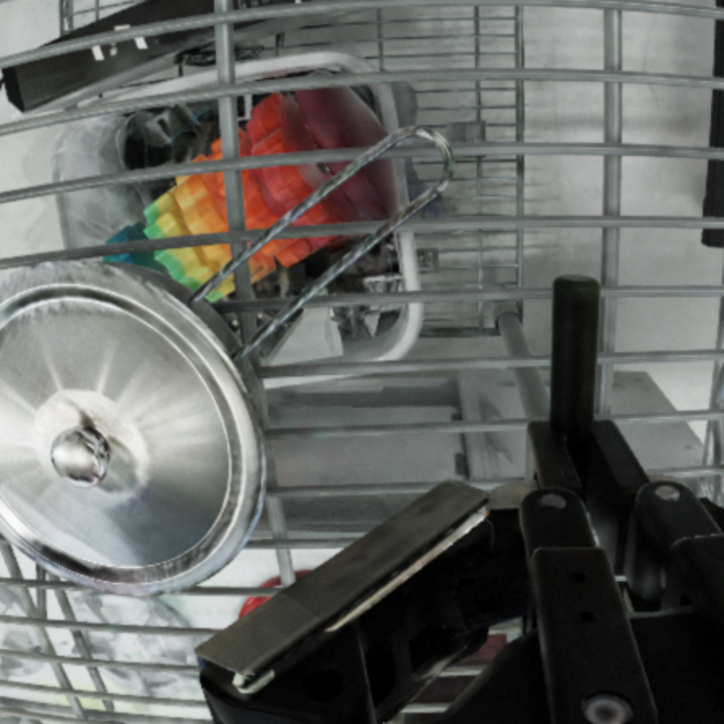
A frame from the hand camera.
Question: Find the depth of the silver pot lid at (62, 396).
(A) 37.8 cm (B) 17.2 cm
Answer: (B) 17.2 cm

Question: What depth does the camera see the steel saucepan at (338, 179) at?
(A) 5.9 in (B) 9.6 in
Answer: (A) 5.9 in

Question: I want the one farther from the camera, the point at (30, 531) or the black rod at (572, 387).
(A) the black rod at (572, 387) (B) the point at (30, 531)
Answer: (B) the point at (30, 531)

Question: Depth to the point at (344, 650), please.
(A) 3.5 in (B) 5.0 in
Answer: (A) 3.5 in

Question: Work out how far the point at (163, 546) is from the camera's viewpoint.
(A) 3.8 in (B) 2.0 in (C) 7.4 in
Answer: (C) 7.4 in

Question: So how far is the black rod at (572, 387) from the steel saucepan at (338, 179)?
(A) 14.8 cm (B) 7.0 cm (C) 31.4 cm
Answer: (B) 7.0 cm

